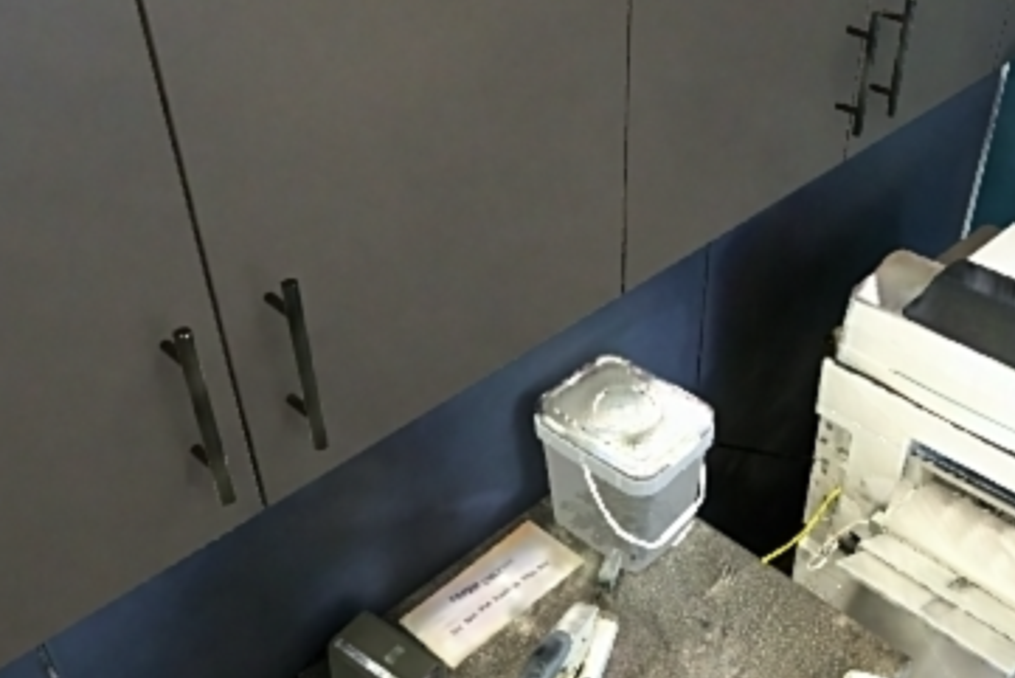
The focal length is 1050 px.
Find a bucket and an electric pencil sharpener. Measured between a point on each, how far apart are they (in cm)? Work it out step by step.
Bucket: pixel (611, 510), depth ≈ 159.7 cm
Electric pencil sharpener: pixel (380, 656), depth ≈ 140.2 cm
Offset in the image plane ≈ 33.8 cm
Depth offset = 159.7 - 140.2 = 19.5 cm
Straight-line distance = sqrt(offset in the image plane^2 + depth offset^2) = sqrt(33.8^2 + 19.5^2) = 39.0 cm
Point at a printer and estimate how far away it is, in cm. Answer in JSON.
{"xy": [937, 620], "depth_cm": 152.9}
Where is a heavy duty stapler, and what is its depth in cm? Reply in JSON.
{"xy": [566, 665], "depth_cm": 136.0}
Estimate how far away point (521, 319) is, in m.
1.01
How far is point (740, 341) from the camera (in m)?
2.10
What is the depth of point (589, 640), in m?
1.48
